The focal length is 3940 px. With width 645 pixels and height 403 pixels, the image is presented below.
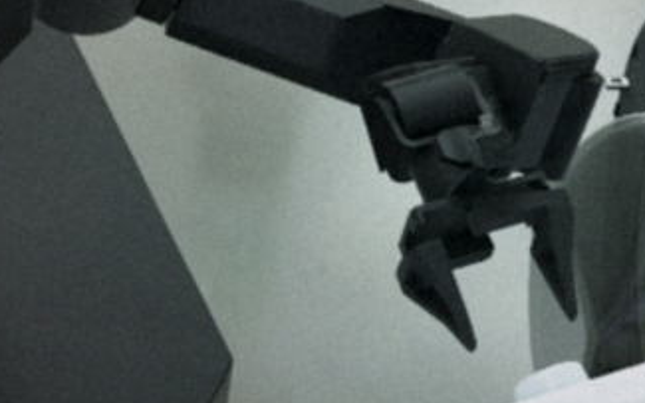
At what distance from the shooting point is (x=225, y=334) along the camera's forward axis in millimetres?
3711

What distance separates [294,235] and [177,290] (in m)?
0.370

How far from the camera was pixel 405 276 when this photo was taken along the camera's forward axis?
2762mm

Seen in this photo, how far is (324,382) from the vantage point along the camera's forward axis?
12.106ft

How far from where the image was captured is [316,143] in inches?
151.62

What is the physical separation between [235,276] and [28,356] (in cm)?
41.4

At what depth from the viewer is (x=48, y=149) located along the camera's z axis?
11.503 feet

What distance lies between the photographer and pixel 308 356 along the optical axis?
370.5 centimetres

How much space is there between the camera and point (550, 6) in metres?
3.980

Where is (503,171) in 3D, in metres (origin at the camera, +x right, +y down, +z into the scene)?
(0.124, -0.020, 2.697)

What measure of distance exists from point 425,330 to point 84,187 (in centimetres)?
41.8

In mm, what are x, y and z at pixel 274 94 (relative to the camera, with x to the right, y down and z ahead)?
(-47, -105, 3882)

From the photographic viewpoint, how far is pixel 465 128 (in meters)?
2.774

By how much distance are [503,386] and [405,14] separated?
72.0 cm

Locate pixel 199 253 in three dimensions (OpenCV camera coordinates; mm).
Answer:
(-117, 49, 3762)

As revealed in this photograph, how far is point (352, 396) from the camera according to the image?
12.086 feet

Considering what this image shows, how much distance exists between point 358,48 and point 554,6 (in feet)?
3.108

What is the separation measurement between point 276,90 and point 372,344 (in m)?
0.309
